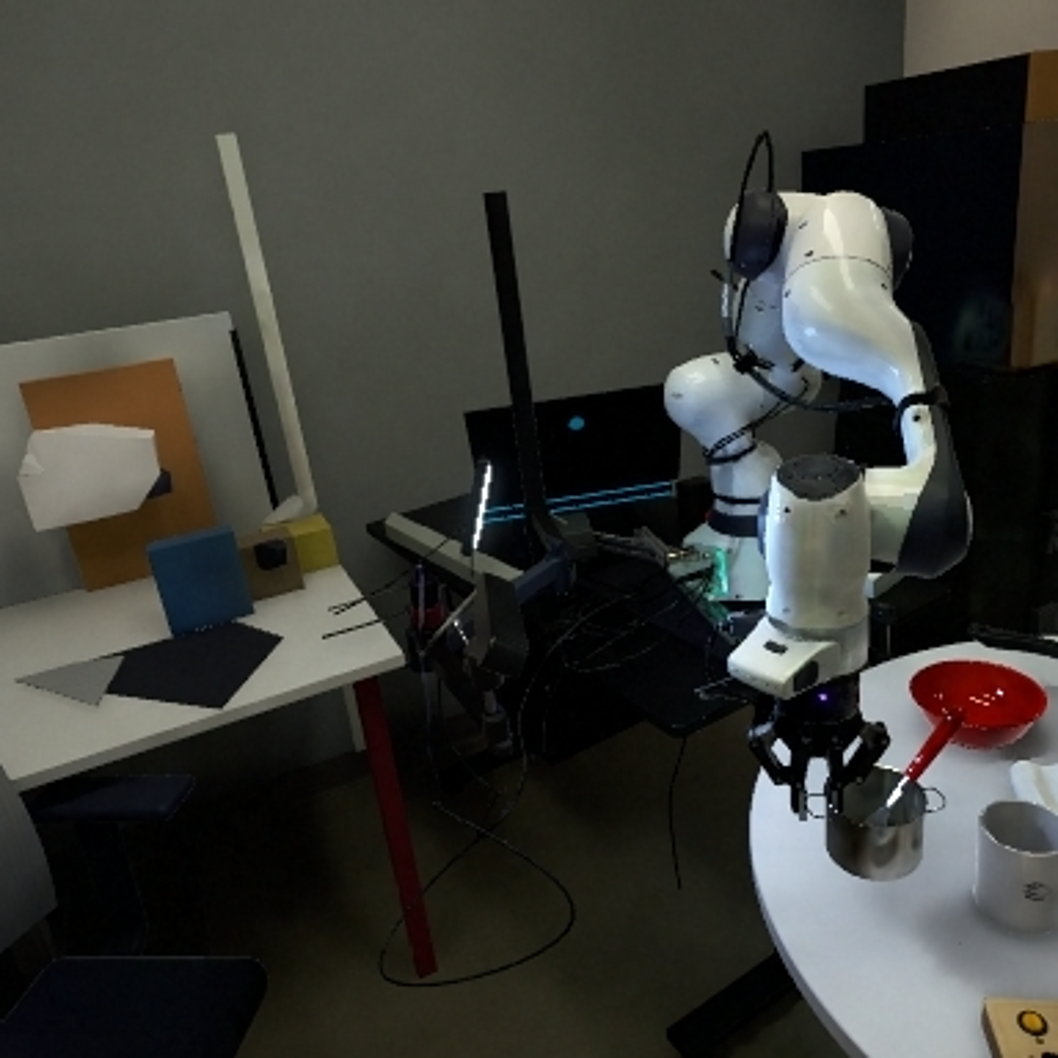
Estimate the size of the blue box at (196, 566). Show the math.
Physical size ~ 18.0 cm
Edges: (188, 534), (213, 624)
Size in the image = sqrt((213 - 188)**2 + (624 - 534)**2) = 93 px
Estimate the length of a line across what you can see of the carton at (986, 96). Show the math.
Physical size ~ 13.7 cm
Edges: (982, 61), (990, 126)
Size in the image = sqrt((990 - 982)**2 + (126 - 61)**2) = 65 px
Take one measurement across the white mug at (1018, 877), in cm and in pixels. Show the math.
Physical size ~ 12.4 cm
Edges: (1007, 928), (1036, 801)
Size in the image = sqrt((1036 - 1007)**2 + (928 - 801)**2) = 130 px
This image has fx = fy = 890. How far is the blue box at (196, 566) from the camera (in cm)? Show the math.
Depth = focal length * physical size / size in the image = 890 * 18.0 / 93 = 172.3 cm
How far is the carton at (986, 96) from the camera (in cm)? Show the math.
Depth = focal length * physical size / size in the image = 890 * 13.7 / 65 = 187.6 cm
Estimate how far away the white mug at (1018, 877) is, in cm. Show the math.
Depth = focal length * physical size / size in the image = 890 * 12.4 / 130 = 84.9 cm
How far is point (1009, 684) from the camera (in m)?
1.179
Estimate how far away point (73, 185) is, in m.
1.767
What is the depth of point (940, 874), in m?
0.937
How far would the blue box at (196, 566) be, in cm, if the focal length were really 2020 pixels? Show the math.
Depth = focal length * physical size / size in the image = 2020 * 18.0 / 93 = 391.0 cm
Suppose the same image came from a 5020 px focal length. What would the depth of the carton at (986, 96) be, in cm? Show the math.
Depth = focal length * physical size / size in the image = 5020 * 13.7 / 65 = 1058.1 cm
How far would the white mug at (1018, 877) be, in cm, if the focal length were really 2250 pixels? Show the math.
Depth = focal length * physical size / size in the image = 2250 * 12.4 / 130 = 214.6 cm
